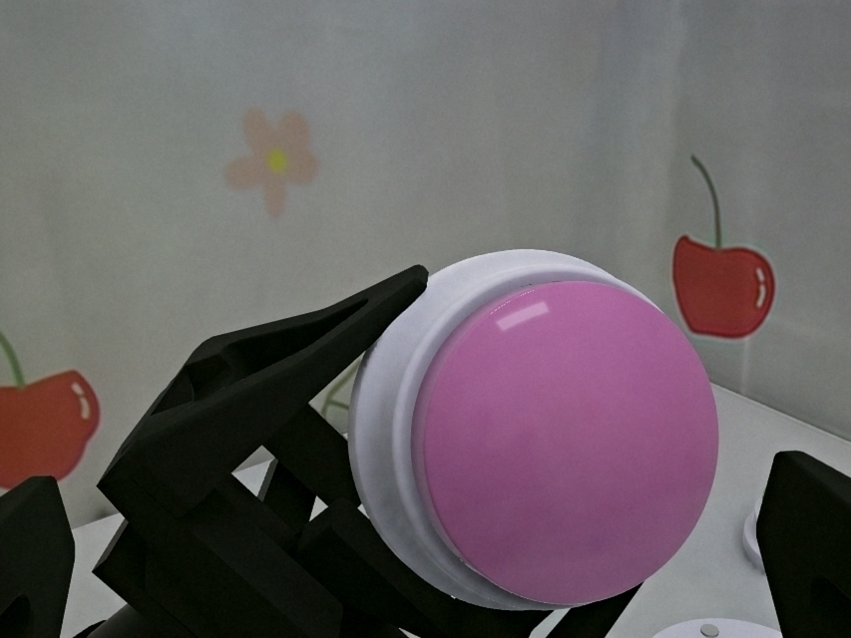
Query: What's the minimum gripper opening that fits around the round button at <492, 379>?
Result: 0.080 m
